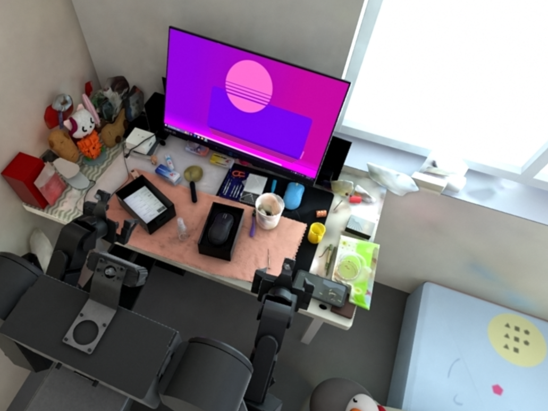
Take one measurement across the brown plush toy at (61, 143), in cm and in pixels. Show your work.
Actual size ≈ 13.5 cm
Edge pixels: (51, 133), (77, 159)
Size in the image = √((77 − 51)² + (159 − 133)²) = 37 px
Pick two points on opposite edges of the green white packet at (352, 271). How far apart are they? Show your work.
Actual size ≈ 12.7 cm
Edge pixels: (333, 268), (374, 276)
Size in the image = √((374 − 333)² + (276 − 268)²) = 42 px
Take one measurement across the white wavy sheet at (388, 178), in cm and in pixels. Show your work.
Actual size ≈ 18.1 cm
Edge pixels: (368, 170), (415, 190)
Size in the image = √((415 − 368)² + (190 − 170)²) = 51 px
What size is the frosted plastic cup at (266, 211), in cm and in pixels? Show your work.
Actual size ≈ 12.3 cm
Edge pixels: (260, 227), (274, 193)
Size in the image = √((274 − 260)² + (227 − 193)²) = 37 px
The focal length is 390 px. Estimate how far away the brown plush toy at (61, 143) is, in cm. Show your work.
Depth = focal length × actual size ÷ size in the image = 390 × 13.5 ÷ 37 = 142.3 cm
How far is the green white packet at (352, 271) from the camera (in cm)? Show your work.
Depth = focal length × actual size ÷ size in the image = 390 × 12.7 ÷ 42 = 117.9 cm
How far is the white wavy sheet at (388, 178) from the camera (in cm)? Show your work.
Depth = focal length × actual size ÷ size in the image = 390 × 18.1 ÷ 51 = 138.4 cm
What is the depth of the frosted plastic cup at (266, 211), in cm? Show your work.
Depth = focal length × actual size ÷ size in the image = 390 × 12.3 ÷ 37 = 129.6 cm
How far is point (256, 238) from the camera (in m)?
1.320
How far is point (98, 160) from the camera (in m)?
1.488
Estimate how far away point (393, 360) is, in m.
1.840
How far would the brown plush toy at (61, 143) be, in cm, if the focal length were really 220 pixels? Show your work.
Depth = focal length × actual size ÷ size in the image = 220 × 13.5 ÷ 37 = 80.3 cm
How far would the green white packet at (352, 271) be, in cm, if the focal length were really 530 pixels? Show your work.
Depth = focal length × actual size ÷ size in the image = 530 × 12.7 ÷ 42 = 160.3 cm
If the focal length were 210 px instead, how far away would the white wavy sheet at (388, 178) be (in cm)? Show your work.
Depth = focal length × actual size ÷ size in the image = 210 × 18.1 ÷ 51 = 74.5 cm
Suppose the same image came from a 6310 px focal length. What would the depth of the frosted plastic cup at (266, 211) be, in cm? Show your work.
Depth = focal length × actual size ÷ size in the image = 6310 × 12.3 ÷ 37 = 2097.6 cm
